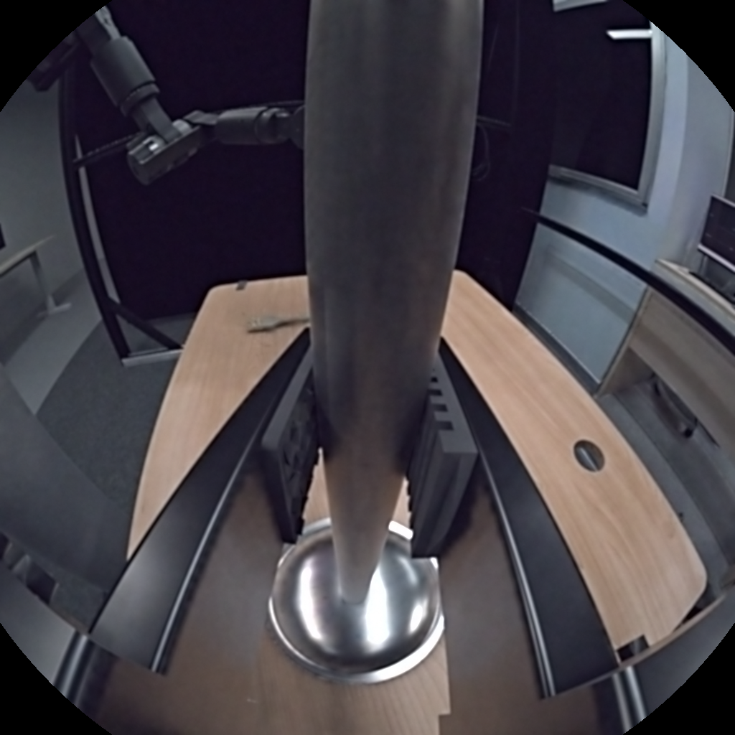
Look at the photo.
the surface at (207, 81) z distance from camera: 825 mm
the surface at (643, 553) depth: 190 mm
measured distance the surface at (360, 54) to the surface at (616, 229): 1601 mm
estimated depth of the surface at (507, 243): 1380 mm
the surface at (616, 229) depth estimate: 978 mm
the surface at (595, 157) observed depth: 944 mm
